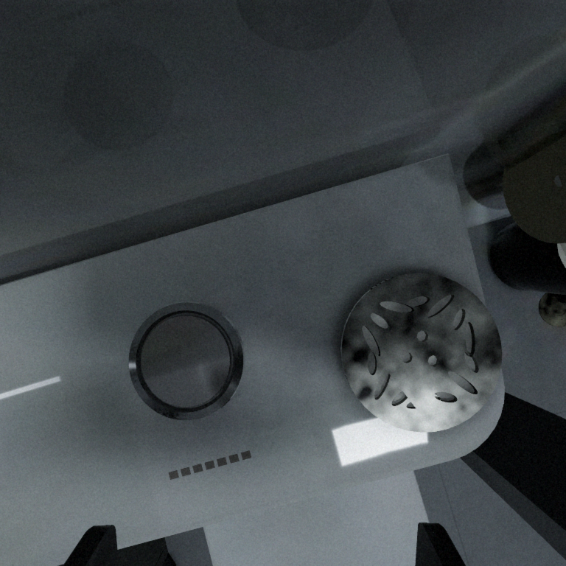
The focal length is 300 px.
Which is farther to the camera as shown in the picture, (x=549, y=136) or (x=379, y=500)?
(x=379, y=500)

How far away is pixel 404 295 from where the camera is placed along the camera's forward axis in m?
0.16

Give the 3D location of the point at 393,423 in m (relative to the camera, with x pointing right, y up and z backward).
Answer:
(0.057, -0.072, -0.153)

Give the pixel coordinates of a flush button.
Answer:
(200, 364)

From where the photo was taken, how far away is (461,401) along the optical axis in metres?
0.15

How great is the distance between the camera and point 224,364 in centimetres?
16.4

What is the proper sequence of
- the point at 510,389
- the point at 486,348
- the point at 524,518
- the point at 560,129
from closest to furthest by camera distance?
the point at 486,348 → the point at 560,129 → the point at 524,518 → the point at 510,389

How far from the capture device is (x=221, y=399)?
16.3 centimetres

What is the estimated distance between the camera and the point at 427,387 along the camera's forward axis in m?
0.15

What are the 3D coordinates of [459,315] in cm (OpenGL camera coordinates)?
(9.4, -1.7, -15.7)

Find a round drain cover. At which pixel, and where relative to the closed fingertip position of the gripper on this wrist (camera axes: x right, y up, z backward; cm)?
(403, 334), offset (6.8, 4.8, -5.7)

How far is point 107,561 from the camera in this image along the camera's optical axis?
8.0cm

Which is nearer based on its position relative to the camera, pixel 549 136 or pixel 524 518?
pixel 549 136

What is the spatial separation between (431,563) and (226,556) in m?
0.56

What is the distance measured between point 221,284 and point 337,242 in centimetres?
7.1

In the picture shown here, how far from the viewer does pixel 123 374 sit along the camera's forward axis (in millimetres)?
169

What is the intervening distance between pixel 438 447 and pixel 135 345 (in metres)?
0.18

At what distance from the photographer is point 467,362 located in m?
0.15

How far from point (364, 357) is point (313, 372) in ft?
0.10
